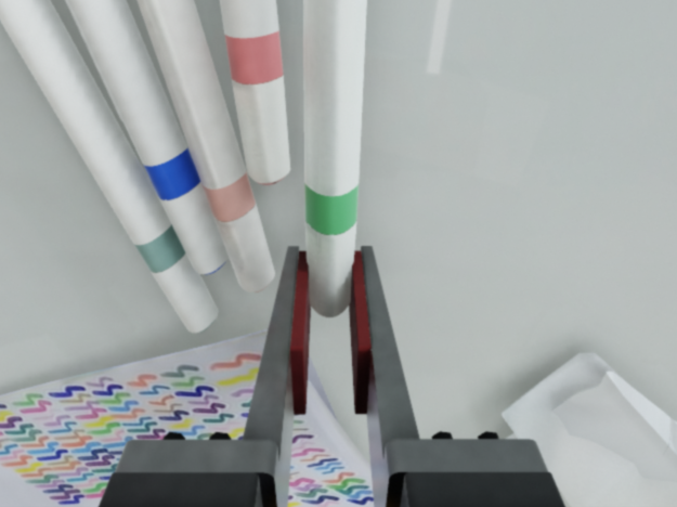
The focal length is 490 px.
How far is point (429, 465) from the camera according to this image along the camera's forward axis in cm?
7.9

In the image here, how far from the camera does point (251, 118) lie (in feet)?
0.426

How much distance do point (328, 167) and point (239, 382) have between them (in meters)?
0.108

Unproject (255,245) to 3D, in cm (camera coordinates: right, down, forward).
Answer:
(-2.7, -0.3, 15.5)

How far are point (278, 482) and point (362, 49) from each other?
0.089 m

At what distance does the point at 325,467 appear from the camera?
0.774ft

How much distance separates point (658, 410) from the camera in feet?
0.615

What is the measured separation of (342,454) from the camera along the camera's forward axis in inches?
8.97

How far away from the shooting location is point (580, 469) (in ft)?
0.633

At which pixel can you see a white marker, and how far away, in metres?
[343,9], 0.098 metres

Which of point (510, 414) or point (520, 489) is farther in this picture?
point (510, 414)

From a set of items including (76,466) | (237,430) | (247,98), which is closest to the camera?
(247,98)

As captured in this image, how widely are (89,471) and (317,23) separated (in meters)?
0.237

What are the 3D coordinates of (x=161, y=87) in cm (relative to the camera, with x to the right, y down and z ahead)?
(-4.9, -4.6, 13.3)

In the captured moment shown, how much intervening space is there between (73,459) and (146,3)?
212 mm

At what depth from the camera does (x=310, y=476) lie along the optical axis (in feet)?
0.790

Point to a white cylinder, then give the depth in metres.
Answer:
[197,297], 0.168 metres

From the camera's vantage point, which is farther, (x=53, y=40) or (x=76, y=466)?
(x=76, y=466)

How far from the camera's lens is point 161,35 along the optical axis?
118 mm
